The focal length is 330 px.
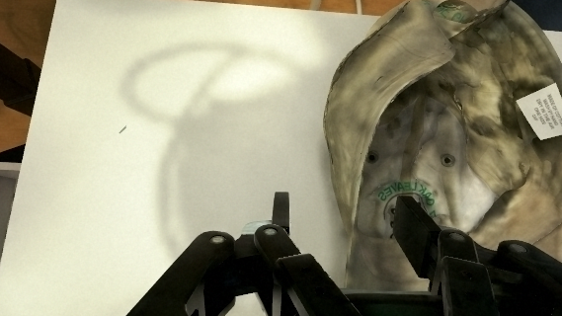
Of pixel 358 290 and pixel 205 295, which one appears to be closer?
pixel 358 290

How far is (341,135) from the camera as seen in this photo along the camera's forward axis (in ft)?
0.567

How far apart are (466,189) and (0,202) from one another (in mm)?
716

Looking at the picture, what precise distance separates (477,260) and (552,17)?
0.869 meters

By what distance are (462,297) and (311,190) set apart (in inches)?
5.93

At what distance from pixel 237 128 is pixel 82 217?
0.387 ft

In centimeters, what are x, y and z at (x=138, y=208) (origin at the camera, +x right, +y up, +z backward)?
(-9.5, -3.4, -22.3)

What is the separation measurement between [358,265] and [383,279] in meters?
0.047

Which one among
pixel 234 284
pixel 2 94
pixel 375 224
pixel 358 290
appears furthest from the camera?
pixel 2 94

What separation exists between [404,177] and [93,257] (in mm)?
213

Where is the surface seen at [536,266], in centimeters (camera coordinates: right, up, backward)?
(8.2, -3.5, -10.4)

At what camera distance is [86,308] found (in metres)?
0.208

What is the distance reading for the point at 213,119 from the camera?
0.239 metres

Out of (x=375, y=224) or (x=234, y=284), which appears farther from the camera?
(x=375, y=224)

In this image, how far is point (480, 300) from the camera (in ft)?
0.271

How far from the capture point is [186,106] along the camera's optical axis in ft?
0.786

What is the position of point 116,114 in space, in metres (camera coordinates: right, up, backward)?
(-0.116, 0.031, -0.236)

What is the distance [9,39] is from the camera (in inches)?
40.94

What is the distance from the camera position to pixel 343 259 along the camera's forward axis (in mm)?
222

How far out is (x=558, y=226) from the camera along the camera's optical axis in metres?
0.208

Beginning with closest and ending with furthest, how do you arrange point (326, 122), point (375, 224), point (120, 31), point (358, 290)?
1. point (358, 290)
2. point (326, 122)
3. point (375, 224)
4. point (120, 31)

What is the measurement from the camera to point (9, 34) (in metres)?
1.044

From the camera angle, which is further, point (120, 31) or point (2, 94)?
point (2, 94)
